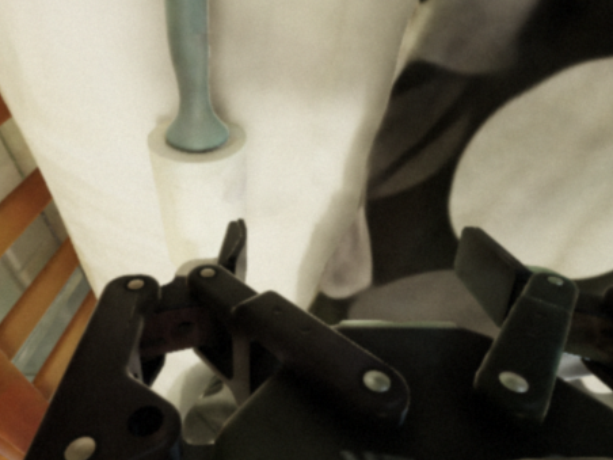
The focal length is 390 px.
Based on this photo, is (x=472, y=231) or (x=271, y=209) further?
(x=271, y=209)

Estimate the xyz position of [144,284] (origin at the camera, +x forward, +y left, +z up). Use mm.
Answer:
(103, 44, -14)

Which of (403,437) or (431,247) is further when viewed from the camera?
(431,247)

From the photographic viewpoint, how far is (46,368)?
0.446m

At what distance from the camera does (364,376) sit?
0.239 ft

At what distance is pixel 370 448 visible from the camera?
6.8 cm

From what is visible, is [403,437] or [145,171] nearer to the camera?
[403,437]

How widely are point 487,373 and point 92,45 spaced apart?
10.70 inches

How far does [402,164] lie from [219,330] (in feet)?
0.442

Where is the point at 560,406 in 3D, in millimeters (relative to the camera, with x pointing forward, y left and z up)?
(79, -49, -34)

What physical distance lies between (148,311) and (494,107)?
160 mm

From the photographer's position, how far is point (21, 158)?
131.1cm

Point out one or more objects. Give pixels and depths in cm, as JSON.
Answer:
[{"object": "cream cylinder", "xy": [200, 217], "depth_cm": 24.7}]

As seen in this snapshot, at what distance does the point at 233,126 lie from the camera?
10.00 inches

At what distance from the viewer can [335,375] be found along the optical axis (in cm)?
7.3

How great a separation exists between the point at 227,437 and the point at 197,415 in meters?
0.453

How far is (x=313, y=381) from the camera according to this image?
76 millimetres

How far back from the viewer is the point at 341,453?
0.066m
